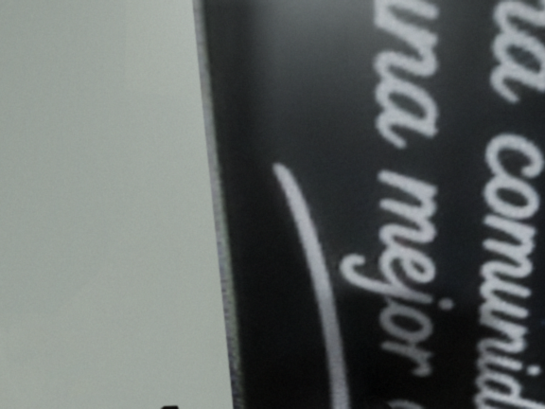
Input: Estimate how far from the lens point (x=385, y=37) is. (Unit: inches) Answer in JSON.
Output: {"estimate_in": 3.0}
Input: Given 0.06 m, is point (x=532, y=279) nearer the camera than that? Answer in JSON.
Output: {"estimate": false}
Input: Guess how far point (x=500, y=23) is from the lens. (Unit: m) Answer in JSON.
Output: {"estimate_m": 0.075}
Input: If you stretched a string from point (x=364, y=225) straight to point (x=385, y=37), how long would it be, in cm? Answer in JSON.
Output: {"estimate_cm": 3.0}
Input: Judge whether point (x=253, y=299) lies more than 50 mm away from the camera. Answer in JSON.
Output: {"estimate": true}
